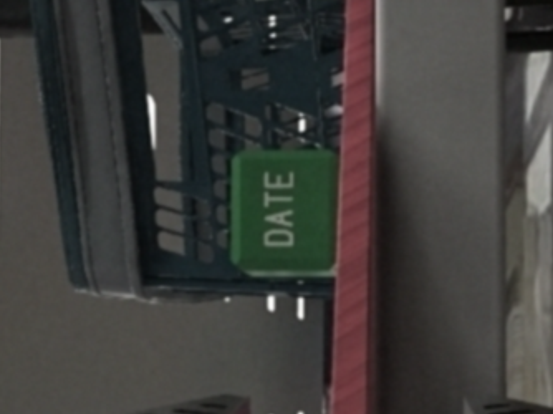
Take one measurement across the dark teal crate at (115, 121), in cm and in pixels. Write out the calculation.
True span ≈ 14.0 cm
Edge pixels: (44, 123), (337, 123)
Apparent span = 337 - 44 = 293 px
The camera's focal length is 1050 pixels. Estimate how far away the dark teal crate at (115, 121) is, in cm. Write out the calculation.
Depth = focal length · true span / apparent span = 1050 · 14.0 / 293 = 50.2 cm
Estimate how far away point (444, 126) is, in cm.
17.6
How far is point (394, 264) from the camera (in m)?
0.176
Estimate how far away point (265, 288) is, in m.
0.503
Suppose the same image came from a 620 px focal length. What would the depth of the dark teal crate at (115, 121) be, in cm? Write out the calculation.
Depth = focal length · true span / apparent span = 620 · 14.0 / 293 = 29.6 cm
